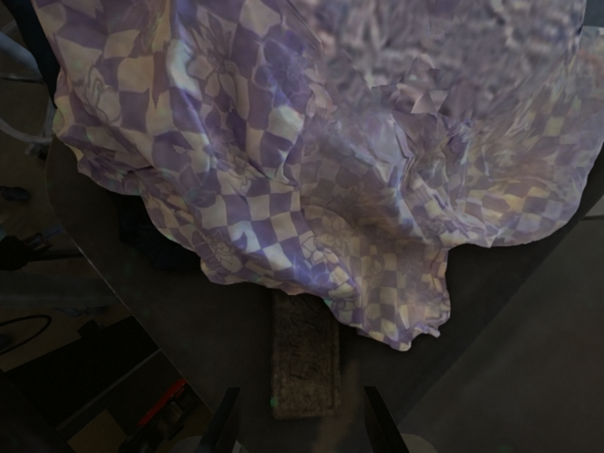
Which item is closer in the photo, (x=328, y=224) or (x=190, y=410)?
(x=328, y=224)

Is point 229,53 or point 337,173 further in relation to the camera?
point 337,173

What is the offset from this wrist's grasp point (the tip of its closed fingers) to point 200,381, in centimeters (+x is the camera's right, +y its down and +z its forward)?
(-8.4, 2.8, 4.7)

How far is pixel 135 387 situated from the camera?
2.439 ft

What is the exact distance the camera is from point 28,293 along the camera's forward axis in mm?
154

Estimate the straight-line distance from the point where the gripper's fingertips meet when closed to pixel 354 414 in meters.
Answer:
0.094

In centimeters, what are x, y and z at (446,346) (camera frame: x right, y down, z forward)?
(13.5, 11.2, 18.7)

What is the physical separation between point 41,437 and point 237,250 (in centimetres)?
21.0

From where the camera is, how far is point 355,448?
6.80 inches

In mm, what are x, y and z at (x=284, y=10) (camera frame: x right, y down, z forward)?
(-8, -95, 88)

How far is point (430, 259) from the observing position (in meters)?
0.178

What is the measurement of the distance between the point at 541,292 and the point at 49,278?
1.894 feet

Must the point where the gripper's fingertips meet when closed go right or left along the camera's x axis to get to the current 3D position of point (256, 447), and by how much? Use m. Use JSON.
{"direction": "left", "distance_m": 0.037}

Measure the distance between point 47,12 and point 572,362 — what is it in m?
0.479

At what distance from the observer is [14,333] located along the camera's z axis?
0.892 metres

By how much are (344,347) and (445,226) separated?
0.435 ft

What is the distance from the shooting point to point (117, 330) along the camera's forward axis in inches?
12.36

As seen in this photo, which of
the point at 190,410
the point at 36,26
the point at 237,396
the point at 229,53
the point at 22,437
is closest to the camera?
the point at 229,53

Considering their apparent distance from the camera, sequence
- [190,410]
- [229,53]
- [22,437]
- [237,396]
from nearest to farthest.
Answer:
[229,53] → [237,396] → [22,437] → [190,410]

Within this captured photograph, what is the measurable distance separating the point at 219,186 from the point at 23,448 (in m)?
0.229

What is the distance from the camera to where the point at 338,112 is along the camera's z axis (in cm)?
10.6

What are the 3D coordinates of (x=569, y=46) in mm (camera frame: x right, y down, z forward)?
(167, -113, 125)

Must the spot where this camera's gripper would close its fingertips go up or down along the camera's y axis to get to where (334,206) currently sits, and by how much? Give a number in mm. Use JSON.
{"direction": "up", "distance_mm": 115}

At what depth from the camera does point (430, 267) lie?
179 mm

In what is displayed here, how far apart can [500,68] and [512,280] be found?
0.613 ft

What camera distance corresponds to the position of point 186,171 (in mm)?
83

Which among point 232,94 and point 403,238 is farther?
point 403,238
